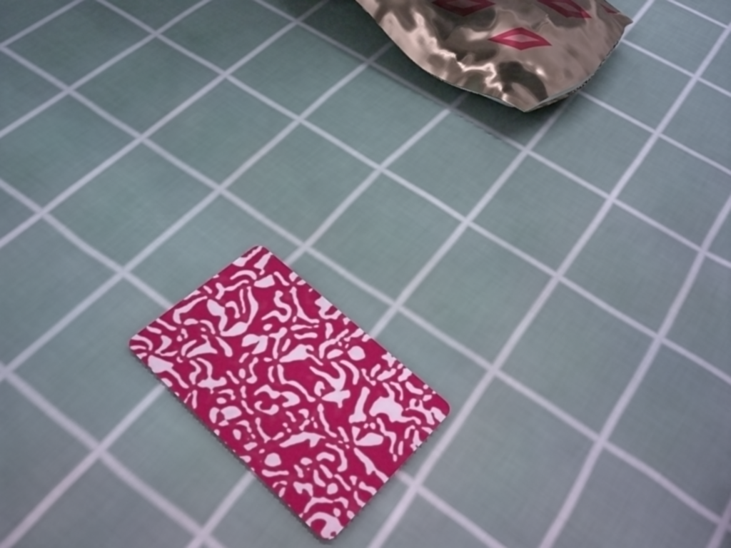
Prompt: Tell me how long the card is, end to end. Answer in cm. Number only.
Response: 8.6

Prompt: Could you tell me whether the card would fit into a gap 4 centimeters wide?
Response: No

